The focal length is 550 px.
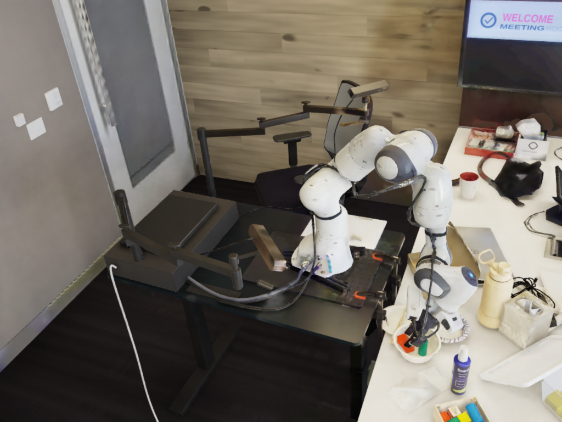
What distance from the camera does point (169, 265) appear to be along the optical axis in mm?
1970

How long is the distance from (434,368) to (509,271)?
39.8 cm

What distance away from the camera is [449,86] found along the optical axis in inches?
129.47

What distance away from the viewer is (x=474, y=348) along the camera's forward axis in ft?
6.026

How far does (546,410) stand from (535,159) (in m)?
1.548

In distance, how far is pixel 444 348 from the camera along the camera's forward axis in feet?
6.066

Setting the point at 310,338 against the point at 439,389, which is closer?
the point at 439,389

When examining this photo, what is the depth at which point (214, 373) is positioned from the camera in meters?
2.778

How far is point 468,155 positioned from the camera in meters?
2.899

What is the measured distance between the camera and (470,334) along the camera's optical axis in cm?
188.8

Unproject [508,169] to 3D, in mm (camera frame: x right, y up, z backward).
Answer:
(1123, 205, -2697)

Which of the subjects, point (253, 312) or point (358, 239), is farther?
point (358, 239)

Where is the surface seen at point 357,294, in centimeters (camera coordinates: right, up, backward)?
(25.9, -28.3, -185.7)

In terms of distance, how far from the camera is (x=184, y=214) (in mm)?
2193

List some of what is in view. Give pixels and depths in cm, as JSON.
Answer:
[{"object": "standing card", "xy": [532, 146], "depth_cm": 277.8}, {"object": "white lid", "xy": [541, 360], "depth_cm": 167.7}, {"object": "water bottle", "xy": [485, 314], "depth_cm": 188.1}, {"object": "white napkin", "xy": [417, 389], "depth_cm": 170.3}, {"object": "grey box", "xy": [518, 320], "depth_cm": 178.6}]

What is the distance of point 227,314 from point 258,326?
21.3 centimetres

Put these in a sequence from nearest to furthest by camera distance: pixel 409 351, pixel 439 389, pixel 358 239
pixel 439 389, pixel 409 351, pixel 358 239

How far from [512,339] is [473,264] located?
0.958 ft
